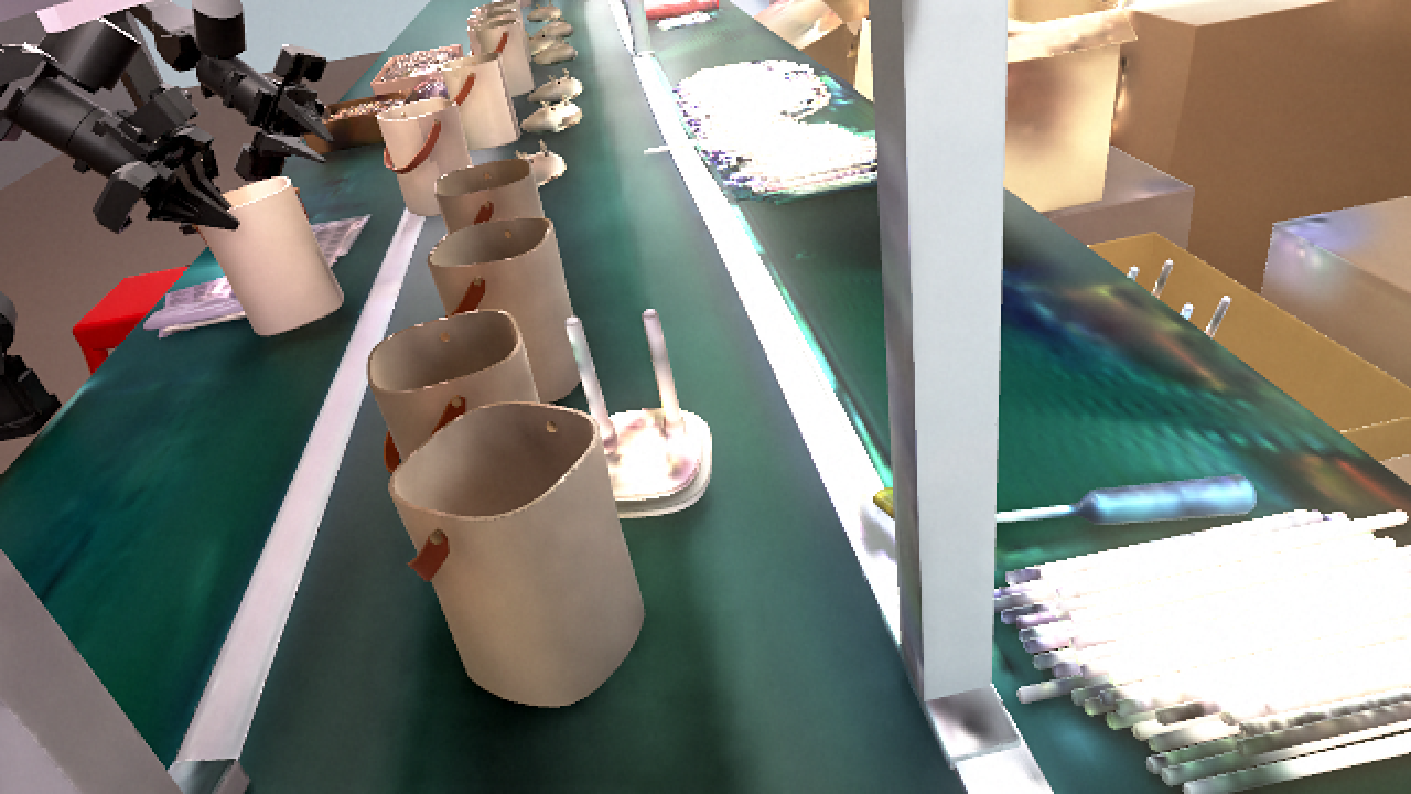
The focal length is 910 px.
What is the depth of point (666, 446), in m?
0.67
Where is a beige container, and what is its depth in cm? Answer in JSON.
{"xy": [270, 281], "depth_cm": 97.9}
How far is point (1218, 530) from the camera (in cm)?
55.5
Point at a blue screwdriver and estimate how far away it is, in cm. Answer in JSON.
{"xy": [1132, 508], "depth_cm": 57.0}
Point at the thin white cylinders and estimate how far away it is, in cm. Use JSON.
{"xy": [757, 157], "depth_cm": 128.0}
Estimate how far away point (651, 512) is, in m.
0.64
